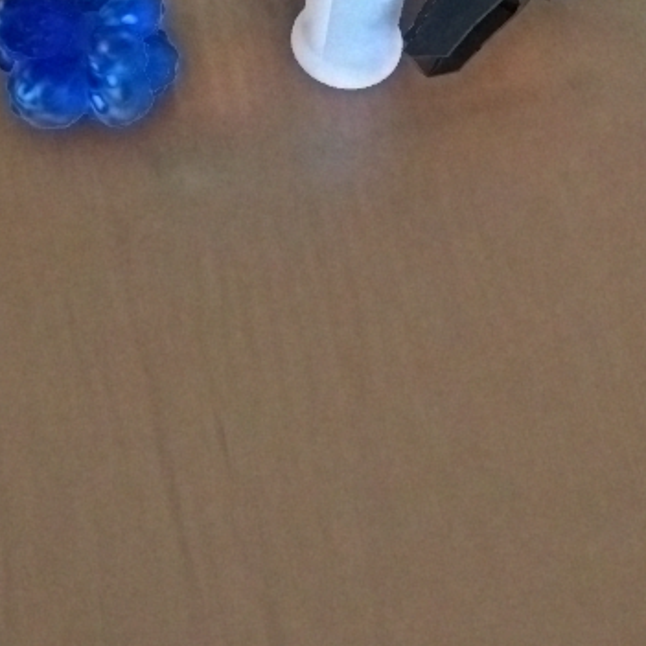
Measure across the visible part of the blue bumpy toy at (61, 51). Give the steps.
Actual span ≈ 4.2 cm
Edge pixels: (1, 71), (161, 19)
Apparent span = √((161 - 1)² + (71 - 19)²) = 168 px
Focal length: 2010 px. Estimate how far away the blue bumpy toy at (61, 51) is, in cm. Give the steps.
Depth = focal length × actual span / apparent span = 2010 × 4.2 / 168 = 50.2 cm
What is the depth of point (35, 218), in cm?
49.2
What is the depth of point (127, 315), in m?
0.48
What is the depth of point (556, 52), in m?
0.54
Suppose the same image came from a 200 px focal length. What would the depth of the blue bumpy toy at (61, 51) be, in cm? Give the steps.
Depth = focal length × actual span / apparent span = 200 × 4.2 / 168 = 5.0 cm
